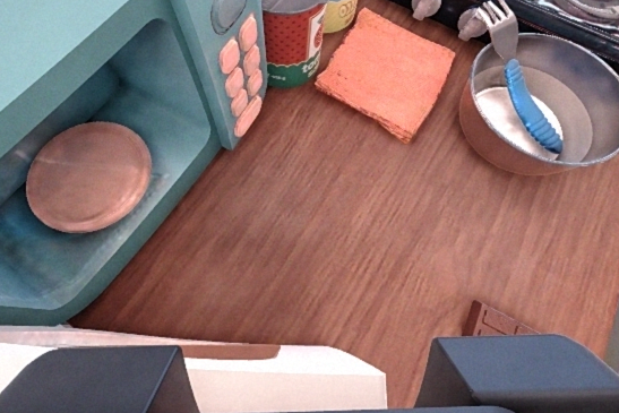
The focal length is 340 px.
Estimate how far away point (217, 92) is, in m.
0.214
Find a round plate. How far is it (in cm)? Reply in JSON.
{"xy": [97, 183], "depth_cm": 23.2}
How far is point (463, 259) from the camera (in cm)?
25.1
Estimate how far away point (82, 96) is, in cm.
24.8
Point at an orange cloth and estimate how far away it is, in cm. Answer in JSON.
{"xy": [381, 76], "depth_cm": 30.4}
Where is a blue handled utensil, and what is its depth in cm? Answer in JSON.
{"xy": [508, 25], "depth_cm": 26.7}
